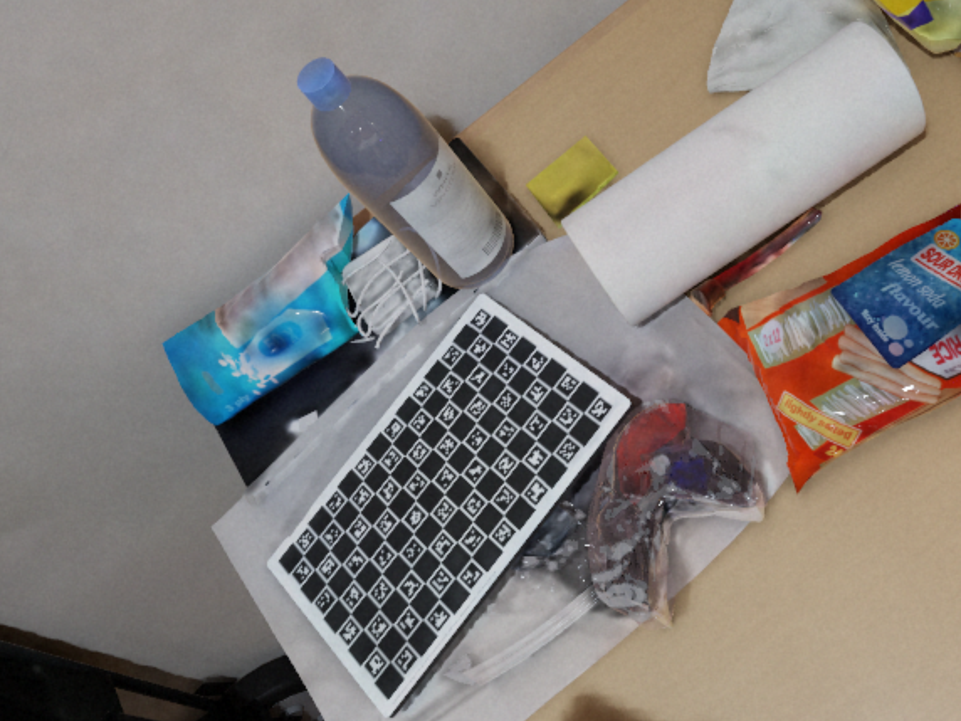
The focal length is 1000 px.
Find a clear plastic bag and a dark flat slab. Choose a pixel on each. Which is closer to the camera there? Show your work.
Clear plastic bag: at (659, 446), depth ≈ 73.7 cm
Dark flat slab: at (281, 407), depth ≈ 90.8 cm
Comparison: 73.7 < 90.8
Answer: clear plastic bag
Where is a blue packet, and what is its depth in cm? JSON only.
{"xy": [946, 271], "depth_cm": 74.8}
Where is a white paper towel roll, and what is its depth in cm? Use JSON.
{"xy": [824, 131], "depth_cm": 75.2}
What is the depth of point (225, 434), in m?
0.92
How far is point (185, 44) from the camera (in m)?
0.79
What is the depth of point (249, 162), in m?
0.90
